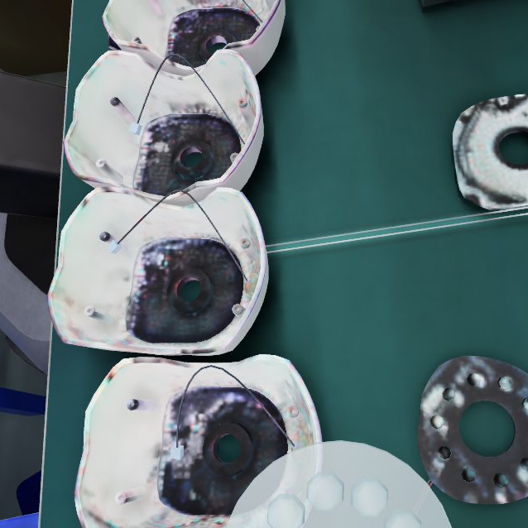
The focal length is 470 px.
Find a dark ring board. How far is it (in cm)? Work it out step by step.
Position in the image: (506, 468)
Opposite edges: (484, 504), (498, 360)
Apparent size = sqrt((498 - 484)^2 + (504 - 360)^2) = 145 px
Actual size ≈ 5.6 cm
Depth = focal length * actual size / apparent size = 470 * 5.6 / 145 = 18.2 cm
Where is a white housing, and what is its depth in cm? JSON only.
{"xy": [146, 491], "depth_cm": 18.6}
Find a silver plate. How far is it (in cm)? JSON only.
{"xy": [526, 115], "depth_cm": 21.9}
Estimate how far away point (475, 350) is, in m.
0.200
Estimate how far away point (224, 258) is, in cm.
22.1
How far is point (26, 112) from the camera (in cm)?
54.4
